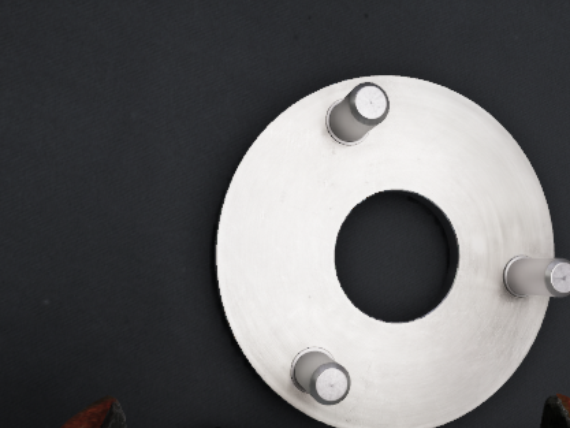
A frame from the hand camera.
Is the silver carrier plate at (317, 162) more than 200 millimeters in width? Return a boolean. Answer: False
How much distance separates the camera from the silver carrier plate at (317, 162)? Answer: 200 millimeters
